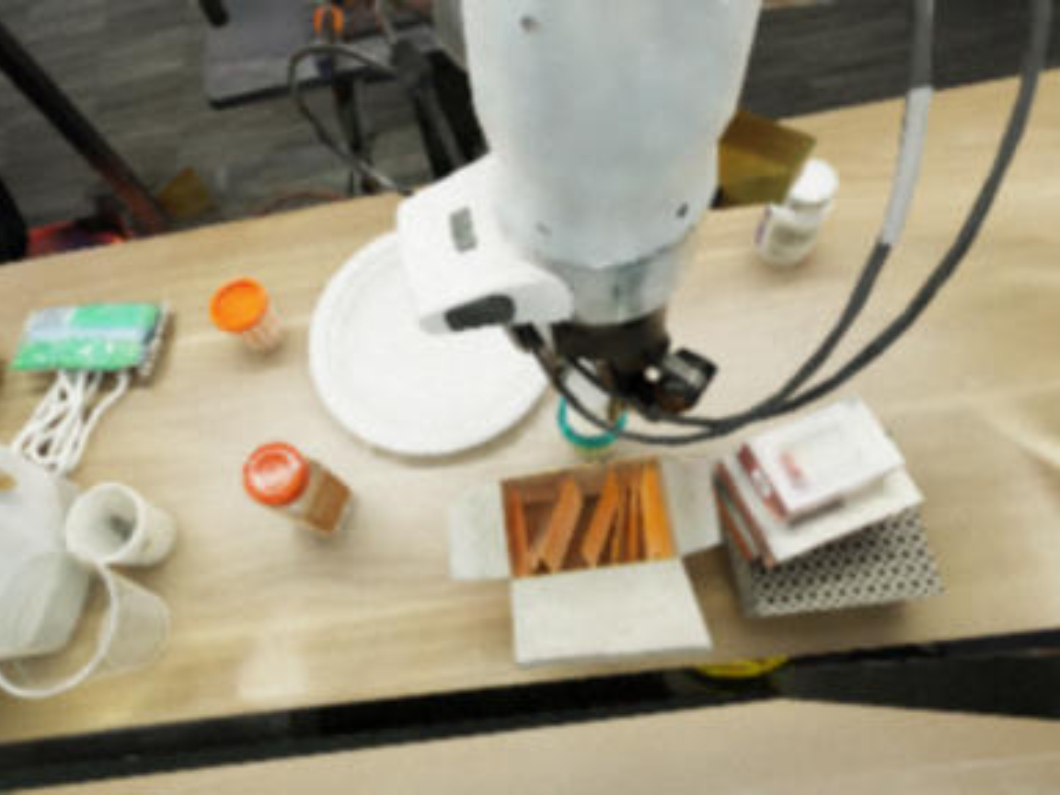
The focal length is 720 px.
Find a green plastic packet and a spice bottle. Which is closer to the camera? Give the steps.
Green plastic packet: at (136, 329), depth: about 64.7 cm
Spice bottle: at (313, 503), depth: about 51.5 cm
Compare the depths: 51.5 < 64.7
Closer: spice bottle
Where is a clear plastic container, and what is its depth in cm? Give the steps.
Position in the image: (51, 630)
Endpoints: (52, 552), (89, 681)
Span in pixels = sqrt((89 - 52)^2 + (681 - 552)^2) = 134 px
Actual span: about 9.3 cm
Depth = focal length * actual span / span in pixels = 720 * 9.3 / 134 = 50.0 cm
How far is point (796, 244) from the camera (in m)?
0.573
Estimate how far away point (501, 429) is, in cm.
56.7
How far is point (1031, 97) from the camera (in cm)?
19.3
